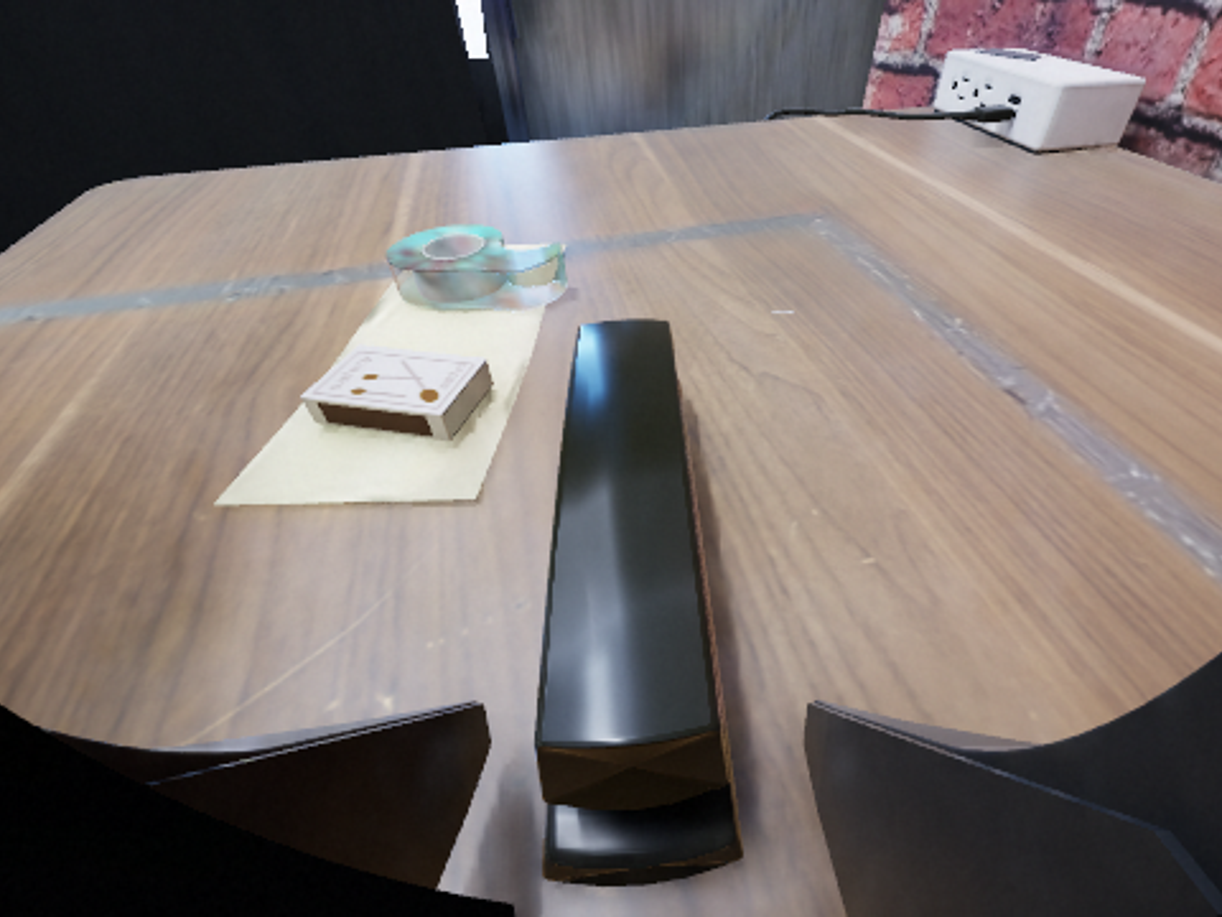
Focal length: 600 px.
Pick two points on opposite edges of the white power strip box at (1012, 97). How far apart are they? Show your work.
True size: about 15.1 cm
Opposite edges: (939, 79), (1124, 125)
Size in pixels = sqrt((1124 - 939)^2 + (125 - 79)^2) = 191 px
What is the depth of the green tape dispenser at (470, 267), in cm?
26.6
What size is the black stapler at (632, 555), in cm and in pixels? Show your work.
True size: about 14.3 cm
Opposite edges: (627, 318), (640, 886)
Size in pixels = sqrt((640 - 627)^2 + (886 - 318)^2) = 568 px
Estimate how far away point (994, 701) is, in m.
0.140
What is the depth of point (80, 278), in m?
0.316
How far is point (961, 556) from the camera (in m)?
0.172
